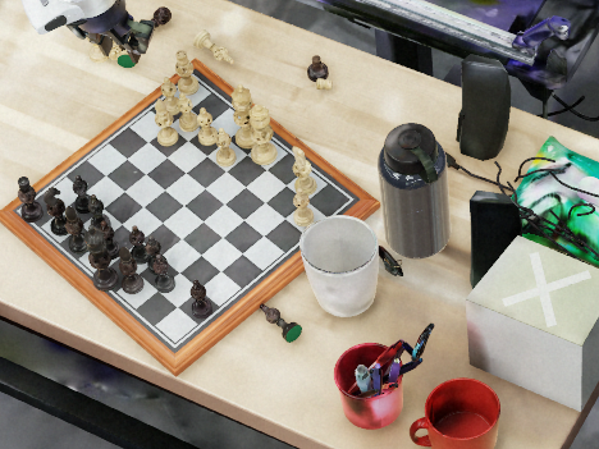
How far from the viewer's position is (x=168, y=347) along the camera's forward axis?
3209 mm

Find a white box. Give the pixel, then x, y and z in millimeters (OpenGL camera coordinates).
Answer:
(526, 339), at (283, -144, -3054)

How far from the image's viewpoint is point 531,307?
3.037 meters

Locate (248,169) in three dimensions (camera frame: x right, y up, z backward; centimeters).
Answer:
(-7.0, 7.6, -337.0)

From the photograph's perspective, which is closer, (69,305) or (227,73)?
(69,305)

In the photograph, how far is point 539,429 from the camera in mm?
3114

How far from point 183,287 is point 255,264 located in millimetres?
101

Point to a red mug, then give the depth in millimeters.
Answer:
[466,415], 3126 millimeters

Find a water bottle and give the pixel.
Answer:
(424,224)

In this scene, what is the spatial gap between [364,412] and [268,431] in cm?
15.4

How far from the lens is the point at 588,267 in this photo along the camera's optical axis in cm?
306.3

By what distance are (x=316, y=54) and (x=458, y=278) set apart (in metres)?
0.442

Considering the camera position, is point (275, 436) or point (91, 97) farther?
point (91, 97)

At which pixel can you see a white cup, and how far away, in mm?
(341,291), 3164 mm

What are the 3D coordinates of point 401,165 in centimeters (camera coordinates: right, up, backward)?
(13.0, 7.5, -312.4)

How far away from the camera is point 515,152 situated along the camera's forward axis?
3.372 m

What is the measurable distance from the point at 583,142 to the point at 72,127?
719mm

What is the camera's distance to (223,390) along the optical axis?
318.7cm

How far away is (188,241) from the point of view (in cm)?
330.8

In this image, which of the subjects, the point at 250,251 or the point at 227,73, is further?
the point at 227,73

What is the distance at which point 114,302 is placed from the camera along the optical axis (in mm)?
3260
